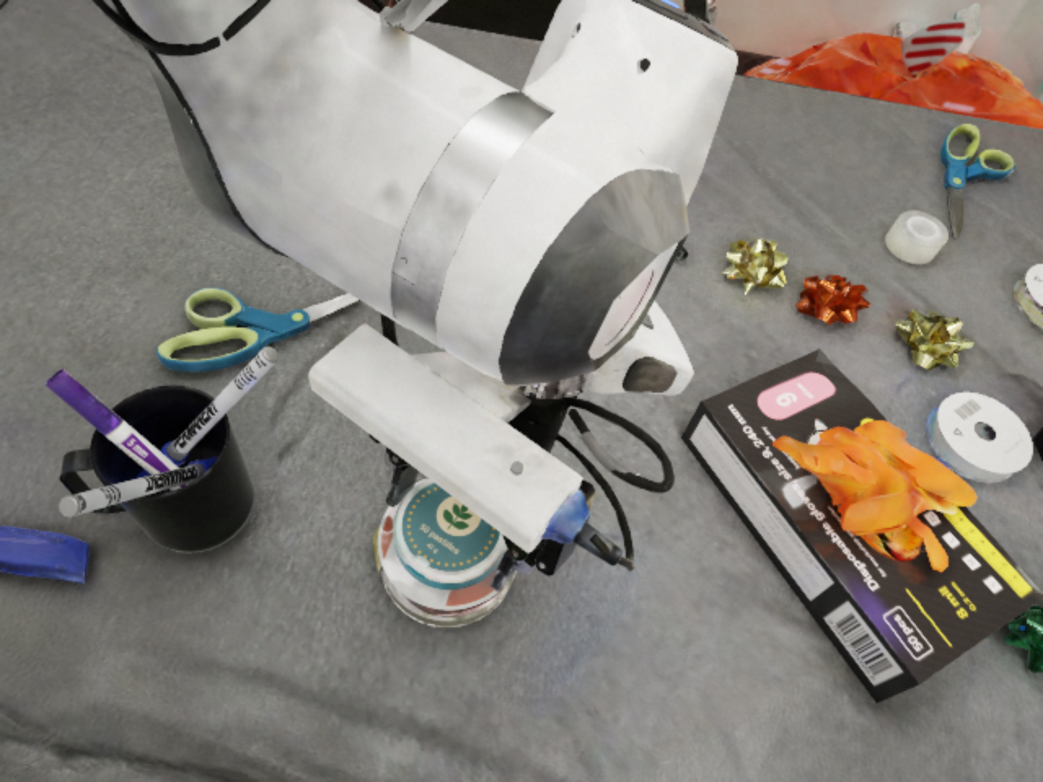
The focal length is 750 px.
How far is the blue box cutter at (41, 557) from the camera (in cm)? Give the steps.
Actual span ≈ 3.3 cm
Opposite edges: (39, 578), (46, 531)
Apparent span = √((46 - 39)² + (578 - 531)²) = 48 px
Depth = focal length × actual span / apparent span = 750 × 3.3 / 48 = 51.6 cm
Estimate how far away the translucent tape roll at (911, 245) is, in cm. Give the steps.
Actual span ≈ 5.8 cm
Opposite edges: (901, 259), (932, 216)
Apparent span = √((932 - 901)² + (259 - 216)²) = 53 px
Depth = focal length × actual span / apparent span = 750 × 5.8 / 53 = 82.1 cm
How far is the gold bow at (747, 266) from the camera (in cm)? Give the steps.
Actual span ≈ 5.2 cm
Opposite edges: (728, 266), (781, 266)
Apparent span = 781 - 728 = 53 px
Depth = focal length × actual span / apparent span = 750 × 5.2 / 53 = 73.6 cm
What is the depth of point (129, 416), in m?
0.495
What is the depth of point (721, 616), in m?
0.556
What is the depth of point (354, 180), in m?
0.240
